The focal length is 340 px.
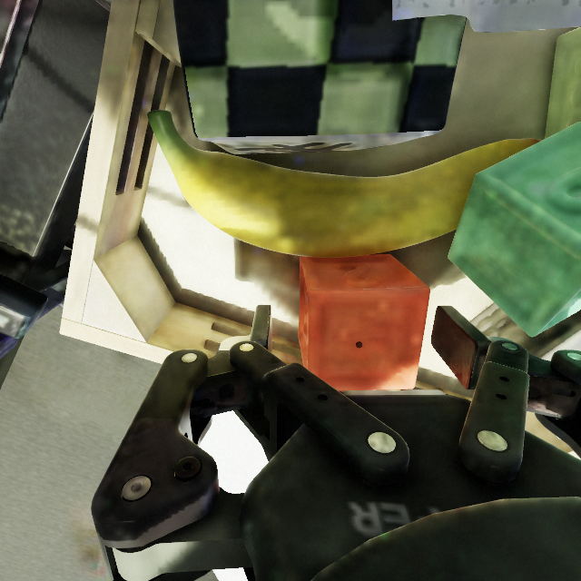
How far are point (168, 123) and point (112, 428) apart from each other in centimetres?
178.7

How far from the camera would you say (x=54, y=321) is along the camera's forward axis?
4.529 feet

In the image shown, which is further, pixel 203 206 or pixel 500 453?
pixel 203 206

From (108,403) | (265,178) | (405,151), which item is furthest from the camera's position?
(108,403)

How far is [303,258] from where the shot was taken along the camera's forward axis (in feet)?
0.622

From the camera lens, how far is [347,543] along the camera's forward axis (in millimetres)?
61

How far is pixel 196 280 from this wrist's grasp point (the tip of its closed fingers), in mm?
90

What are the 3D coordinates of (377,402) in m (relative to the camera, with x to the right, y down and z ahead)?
(0.024, 0.031, 0.096)

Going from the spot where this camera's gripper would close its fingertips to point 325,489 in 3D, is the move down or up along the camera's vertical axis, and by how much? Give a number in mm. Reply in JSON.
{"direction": "down", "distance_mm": 29}

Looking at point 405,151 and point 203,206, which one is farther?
point 405,151

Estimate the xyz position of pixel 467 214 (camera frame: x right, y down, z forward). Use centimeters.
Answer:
(7.7, -3.3, 14.9)

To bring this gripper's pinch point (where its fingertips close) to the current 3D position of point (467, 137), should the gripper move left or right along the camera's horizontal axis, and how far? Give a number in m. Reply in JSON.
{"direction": "right", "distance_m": 0.061}

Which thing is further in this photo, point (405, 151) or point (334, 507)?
point (405, 151)

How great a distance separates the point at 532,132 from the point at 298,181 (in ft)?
0.411

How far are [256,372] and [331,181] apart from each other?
96mm

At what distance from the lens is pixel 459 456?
0.077m

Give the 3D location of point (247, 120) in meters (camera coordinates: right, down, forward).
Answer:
(-0.013, -0.050, 0.101)

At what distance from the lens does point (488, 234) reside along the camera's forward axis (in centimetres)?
14.6

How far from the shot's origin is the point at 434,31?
0.305ft

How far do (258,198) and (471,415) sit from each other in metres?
0.113

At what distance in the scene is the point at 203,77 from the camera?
3.81 inches

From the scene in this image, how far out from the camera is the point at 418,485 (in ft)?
0.236

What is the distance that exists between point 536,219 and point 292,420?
10.7cm

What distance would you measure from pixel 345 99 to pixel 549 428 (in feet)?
0.418

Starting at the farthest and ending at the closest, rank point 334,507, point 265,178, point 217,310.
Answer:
point 217,310 > point 265,178 > point 334,507

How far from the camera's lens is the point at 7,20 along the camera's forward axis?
0.175 m

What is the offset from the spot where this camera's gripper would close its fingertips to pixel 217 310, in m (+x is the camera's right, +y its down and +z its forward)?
(-0.074, 0.001, 0.033)
